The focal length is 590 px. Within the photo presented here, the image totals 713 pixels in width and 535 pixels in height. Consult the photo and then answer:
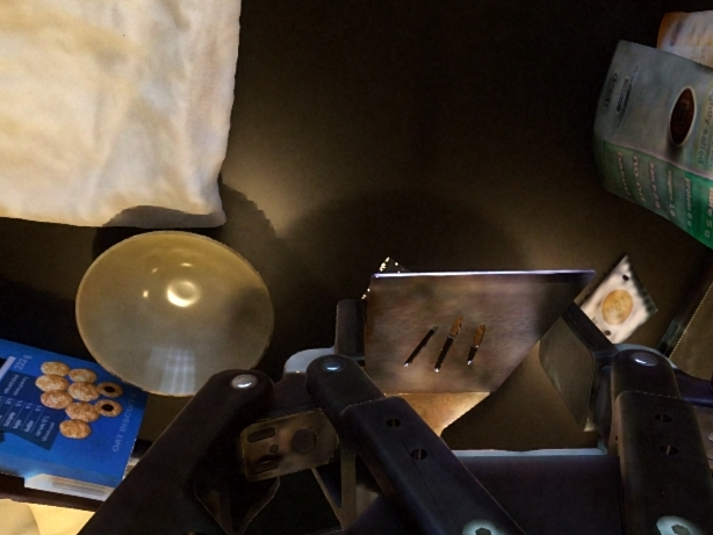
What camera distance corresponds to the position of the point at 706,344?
2.130ft

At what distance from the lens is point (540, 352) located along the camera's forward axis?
17.1cm

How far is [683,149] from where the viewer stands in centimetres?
42.1

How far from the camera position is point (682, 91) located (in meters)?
0.417

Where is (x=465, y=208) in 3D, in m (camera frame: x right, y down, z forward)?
(0.105, -0.057, 0.566)

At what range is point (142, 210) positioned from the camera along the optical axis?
0.501m

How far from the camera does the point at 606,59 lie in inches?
20.54

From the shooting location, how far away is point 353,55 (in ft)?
1.619

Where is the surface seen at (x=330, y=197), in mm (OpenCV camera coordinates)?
(-24, -64, 544)

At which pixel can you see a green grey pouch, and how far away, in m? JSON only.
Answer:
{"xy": [704, 176], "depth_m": 0.409}

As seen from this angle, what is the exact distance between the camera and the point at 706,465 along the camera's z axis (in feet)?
0.288

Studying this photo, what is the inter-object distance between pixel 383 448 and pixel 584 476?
32 millimetres

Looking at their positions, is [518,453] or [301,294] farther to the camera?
[301,294]

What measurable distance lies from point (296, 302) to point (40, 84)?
284mm

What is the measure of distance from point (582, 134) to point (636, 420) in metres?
0.502

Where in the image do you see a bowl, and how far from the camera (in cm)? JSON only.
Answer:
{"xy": [173, 325], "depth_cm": 56.9}

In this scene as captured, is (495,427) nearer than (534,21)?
No

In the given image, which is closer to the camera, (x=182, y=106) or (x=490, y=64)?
(x=182, y=106)

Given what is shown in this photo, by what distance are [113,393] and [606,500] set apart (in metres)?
0.548
